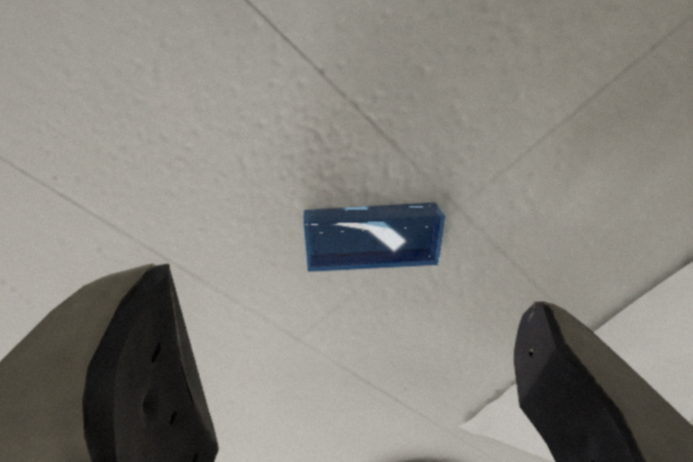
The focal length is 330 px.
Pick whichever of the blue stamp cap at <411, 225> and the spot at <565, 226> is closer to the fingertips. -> the blue stamp cap at <411, 225>
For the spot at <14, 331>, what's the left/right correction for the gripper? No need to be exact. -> left by 15 cm
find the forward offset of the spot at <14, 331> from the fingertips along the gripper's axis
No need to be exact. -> 4 cm
